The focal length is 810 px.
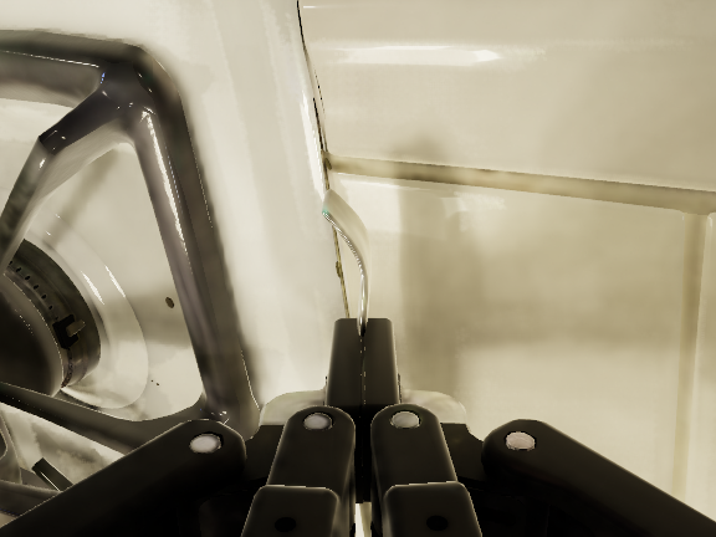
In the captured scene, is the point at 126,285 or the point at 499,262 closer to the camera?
the point at 499,262

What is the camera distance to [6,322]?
0.992ft

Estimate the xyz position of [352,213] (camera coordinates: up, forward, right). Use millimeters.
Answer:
(12, 170, -1)

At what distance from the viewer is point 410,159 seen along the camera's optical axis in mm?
170

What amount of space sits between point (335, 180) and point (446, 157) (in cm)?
3.1

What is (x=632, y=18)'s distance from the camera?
0.131 m

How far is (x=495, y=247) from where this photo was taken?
6.63 inches

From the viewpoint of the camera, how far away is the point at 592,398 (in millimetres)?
172

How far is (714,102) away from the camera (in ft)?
0.432

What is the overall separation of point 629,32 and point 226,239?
0.405 ft

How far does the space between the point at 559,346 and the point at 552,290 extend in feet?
0.044

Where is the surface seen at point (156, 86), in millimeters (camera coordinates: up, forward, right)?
(44, 199, -49)

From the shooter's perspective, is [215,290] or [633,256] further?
[215,290]

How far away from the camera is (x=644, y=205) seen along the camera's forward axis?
14.7 cm

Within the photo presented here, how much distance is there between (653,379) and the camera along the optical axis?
162mm

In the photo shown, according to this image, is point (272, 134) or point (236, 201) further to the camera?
point (236, 201)

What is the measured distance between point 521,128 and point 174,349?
0.190 meters
